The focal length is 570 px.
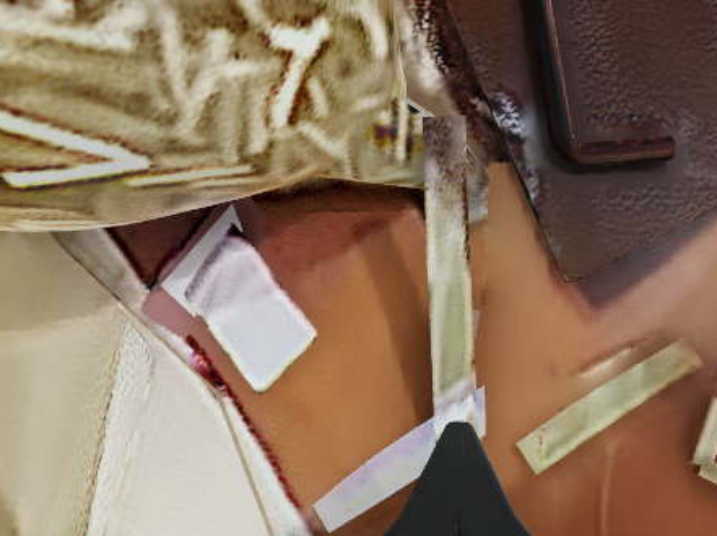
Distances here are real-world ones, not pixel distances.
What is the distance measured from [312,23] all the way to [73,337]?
9.8 cm

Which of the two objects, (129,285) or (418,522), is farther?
(129,285)

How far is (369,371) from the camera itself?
13.8 cm

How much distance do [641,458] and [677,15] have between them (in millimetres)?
118

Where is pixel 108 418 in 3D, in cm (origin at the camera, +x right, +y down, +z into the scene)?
(-5.4, 3.4, 14.0)

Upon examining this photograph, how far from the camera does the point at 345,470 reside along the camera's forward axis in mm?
133

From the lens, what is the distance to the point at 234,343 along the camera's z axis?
14.4 centimetres

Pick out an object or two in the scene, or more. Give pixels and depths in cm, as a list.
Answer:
- dark hex key (558, 101): 13.8 cm
- whitish strip (332, 505): 13.0 cm
- small white paper scrap (275, 322): 14.4 cm
- pale yellow strips (438, 164): 11.3 cm

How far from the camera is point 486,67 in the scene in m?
0.151

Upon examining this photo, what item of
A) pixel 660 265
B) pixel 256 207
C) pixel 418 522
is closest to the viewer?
pixel 418 522

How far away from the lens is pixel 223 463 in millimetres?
136

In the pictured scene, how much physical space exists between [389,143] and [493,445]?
73 mm

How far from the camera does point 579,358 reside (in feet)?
0.424

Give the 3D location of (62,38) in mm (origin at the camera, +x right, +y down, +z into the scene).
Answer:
(-35, -28, 79)

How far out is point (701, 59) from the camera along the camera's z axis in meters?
0.140

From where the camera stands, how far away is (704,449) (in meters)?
0.114

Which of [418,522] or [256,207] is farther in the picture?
[256,207]

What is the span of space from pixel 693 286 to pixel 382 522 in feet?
0.305
